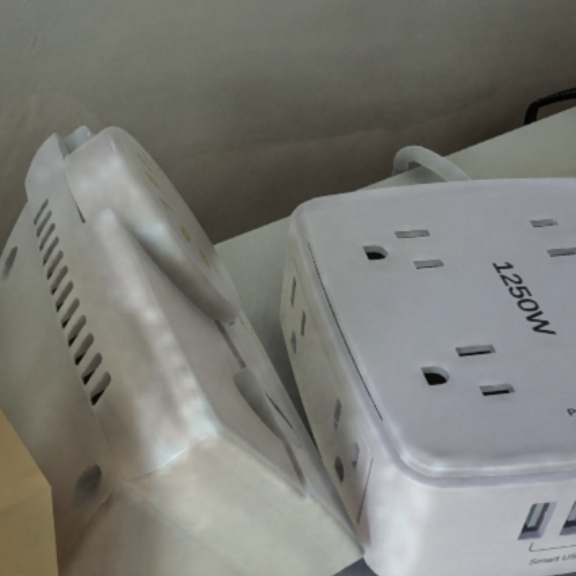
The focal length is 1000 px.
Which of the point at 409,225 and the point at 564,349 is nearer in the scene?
the point at 564,349

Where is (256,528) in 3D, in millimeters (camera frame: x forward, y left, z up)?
(201, 6, -49)

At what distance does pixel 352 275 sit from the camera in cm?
25.1

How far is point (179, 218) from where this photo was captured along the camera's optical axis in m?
0.23

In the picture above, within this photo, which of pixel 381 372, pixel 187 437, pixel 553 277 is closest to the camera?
pixel 187 437

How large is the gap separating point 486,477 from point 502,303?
0.178 ft

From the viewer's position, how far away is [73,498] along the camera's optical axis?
0.644 feet

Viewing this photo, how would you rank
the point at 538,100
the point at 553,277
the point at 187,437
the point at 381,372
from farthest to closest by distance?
1. the point at 538,100
2. the point at 553,277
3. the point at 381,372
4. the point at 187,437

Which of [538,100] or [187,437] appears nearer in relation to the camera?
[187,437]

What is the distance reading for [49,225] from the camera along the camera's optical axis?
22.1cm

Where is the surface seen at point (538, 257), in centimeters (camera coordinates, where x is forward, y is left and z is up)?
(26.3, -6.5, 0.8)

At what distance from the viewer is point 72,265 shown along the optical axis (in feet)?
0.68

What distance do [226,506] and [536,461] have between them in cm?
6.6

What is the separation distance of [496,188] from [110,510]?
15.2cm

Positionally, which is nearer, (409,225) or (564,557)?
(564,557)

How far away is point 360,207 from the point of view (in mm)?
273

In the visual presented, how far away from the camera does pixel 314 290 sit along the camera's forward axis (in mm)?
249

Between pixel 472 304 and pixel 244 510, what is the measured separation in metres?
0.08

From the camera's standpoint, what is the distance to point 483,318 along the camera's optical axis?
243mm

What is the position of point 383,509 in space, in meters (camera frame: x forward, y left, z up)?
(0.218, -0.021, -0.048)

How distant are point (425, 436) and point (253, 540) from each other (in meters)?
0.04

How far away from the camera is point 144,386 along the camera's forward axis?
18.4cm

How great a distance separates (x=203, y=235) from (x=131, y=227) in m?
0.04
